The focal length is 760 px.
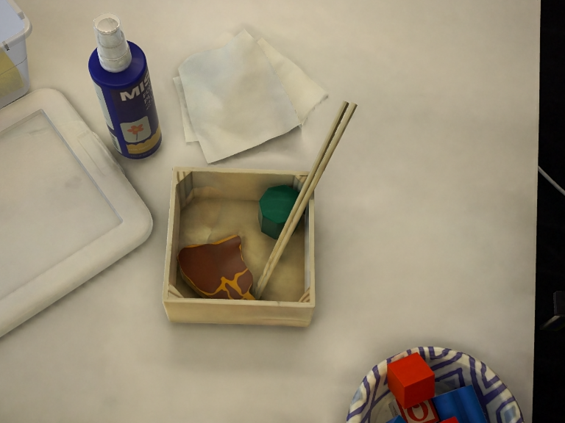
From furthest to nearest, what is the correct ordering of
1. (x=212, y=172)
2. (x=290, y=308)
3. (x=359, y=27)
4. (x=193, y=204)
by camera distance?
1. (x=359, y=27)
2. (x=193, y=204)
3. (x=212, y=172)
4. (x=290, y=308)

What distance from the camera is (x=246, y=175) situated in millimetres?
706

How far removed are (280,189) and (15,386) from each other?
301 mm

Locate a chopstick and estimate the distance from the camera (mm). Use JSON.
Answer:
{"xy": [294, 211], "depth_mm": 696}

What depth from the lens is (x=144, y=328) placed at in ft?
2.302

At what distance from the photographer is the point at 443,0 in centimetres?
87.4

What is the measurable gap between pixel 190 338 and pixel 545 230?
1.094 metres

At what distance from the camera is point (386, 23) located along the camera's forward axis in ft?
2.813

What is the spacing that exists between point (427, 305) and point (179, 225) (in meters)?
0.250

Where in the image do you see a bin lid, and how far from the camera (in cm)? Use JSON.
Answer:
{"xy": [7, 221], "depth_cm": 73.0}

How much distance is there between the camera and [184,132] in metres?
0.788

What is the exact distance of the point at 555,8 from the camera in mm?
1829

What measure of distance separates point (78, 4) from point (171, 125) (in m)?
0.192

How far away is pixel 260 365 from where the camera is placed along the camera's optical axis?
0.693 m

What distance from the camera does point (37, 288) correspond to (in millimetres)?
699

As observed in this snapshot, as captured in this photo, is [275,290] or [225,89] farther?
[225,89]

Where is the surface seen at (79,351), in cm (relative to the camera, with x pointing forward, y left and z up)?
(69.0, 18.7, -12.9)

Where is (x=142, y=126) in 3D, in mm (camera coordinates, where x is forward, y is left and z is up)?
(717, 133, 81)

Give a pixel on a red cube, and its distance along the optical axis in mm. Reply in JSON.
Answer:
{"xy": [413, 388], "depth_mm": 634}

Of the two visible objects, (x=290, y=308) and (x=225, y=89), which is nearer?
(x=290, y=308)

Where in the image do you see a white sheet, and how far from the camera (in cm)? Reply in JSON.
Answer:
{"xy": [217, 100], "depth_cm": 77.1}
